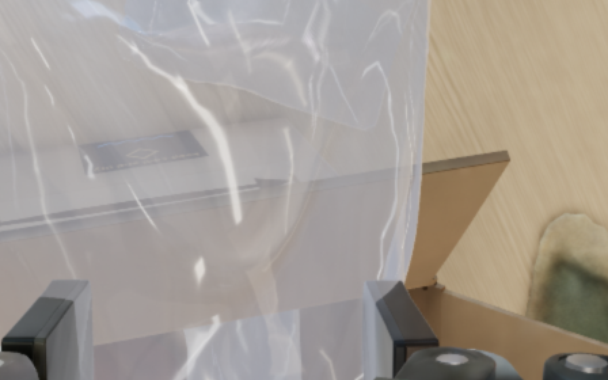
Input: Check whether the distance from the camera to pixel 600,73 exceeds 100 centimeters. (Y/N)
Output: N.
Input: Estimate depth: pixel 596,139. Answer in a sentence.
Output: From the lens, pixel 596,139 is about 65.8 centimeters away.
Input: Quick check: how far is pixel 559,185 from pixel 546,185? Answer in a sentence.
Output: Measured point to point, pixel 559,185 and pixel 546,185 are 1.0 centimeters apart.
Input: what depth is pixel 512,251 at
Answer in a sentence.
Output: Pixel 512,251 is at a depth of 66.8 centimeters.
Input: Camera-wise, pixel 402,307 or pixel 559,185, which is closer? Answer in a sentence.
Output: Comparing pixel 402,307 and pixel 559,185, the smaller distance from the camera belongs to pixel 402,307.
